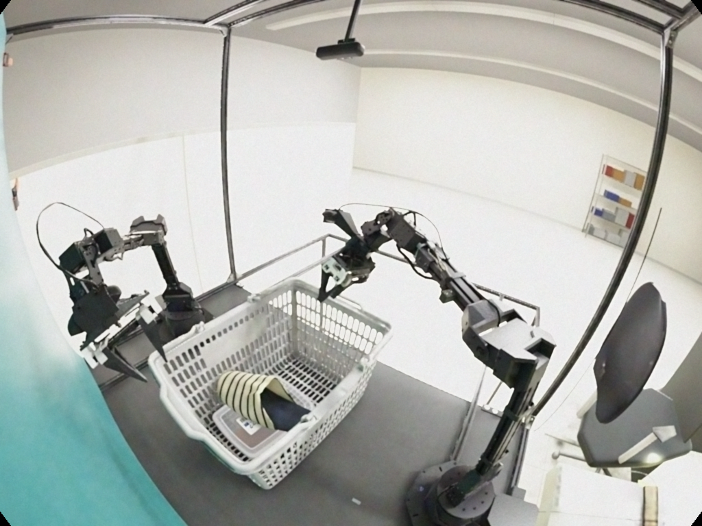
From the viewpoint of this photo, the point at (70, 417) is 26.1 centimeters away.
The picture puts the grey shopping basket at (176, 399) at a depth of 41.3 centimeters.
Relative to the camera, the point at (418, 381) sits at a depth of 81.5 centimeters.
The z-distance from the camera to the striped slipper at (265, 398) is 61.2 centimeters.
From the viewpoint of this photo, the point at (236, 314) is 64.7 centimeters away.
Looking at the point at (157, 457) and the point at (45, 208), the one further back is the point at (157, 457).
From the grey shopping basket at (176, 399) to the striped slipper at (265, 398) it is 23.8 centimeters.
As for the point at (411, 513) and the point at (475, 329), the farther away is the point at (411, 513).
